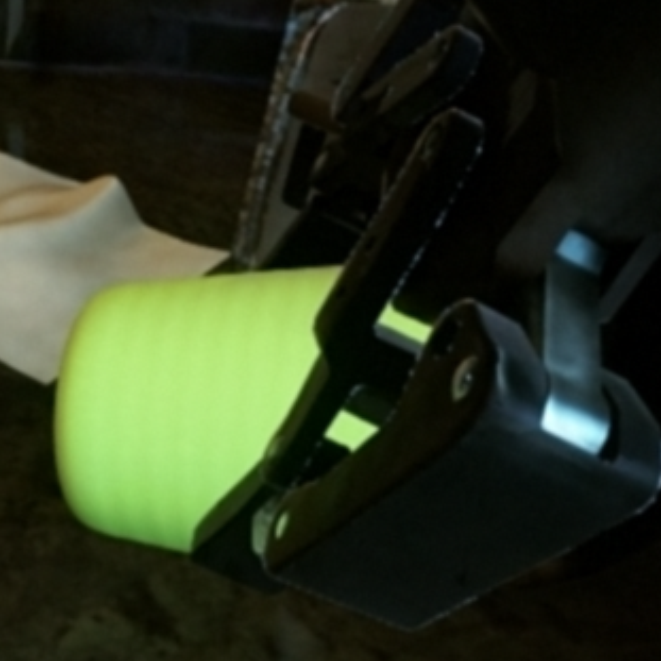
**Question:** Which has the larger distance to the camera, point (362, 151) or the creased white sheet at (9, 270)?
**Answer:** the creased white sheet at (9, 270)

**Question:** Which one's further back, point (56, 368) or point (249, 18)?
**Answer:** point (249, 18)

**Question:** I'd like the distance from the camera to point (577, 430). Report lengths in inches.
**Answer:** 5.1 in

**Question:** State how much farther from the camera point (341, 22) is than point (530, 311). Report lengths in inches.
**Answer:** 8.0 in

